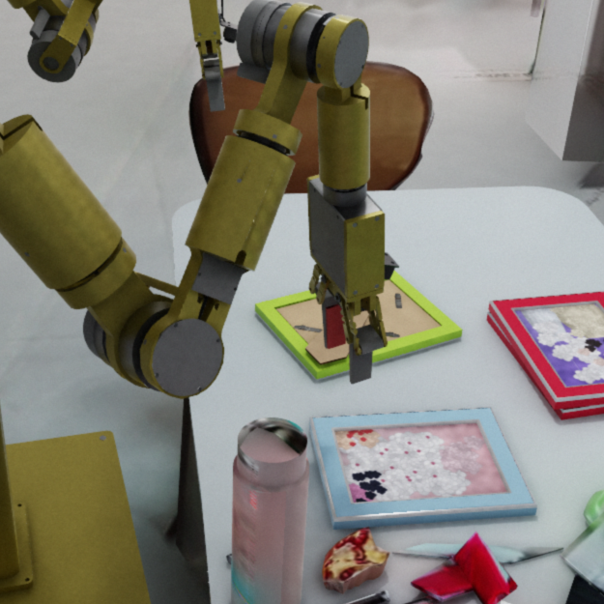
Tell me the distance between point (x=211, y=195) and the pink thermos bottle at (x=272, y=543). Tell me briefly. 30.9 cm
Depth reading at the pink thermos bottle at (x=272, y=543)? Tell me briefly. Somewhere near 95.9 cm.
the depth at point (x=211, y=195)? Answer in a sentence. That's 94.6 cm.
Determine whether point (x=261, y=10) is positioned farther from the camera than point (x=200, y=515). No
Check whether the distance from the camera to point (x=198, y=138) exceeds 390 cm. No
